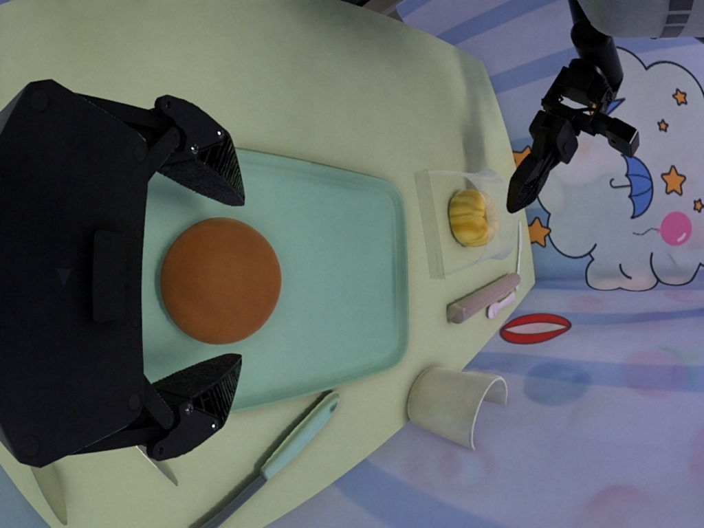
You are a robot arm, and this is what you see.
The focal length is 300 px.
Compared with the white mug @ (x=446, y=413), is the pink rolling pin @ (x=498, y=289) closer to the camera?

Nope

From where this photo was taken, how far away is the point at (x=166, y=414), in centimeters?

8.9cm

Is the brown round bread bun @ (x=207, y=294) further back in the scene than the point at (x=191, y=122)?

Yep

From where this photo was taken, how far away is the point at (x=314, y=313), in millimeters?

285mm

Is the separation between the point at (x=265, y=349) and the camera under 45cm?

Yep

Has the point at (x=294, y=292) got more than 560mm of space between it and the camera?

Nope

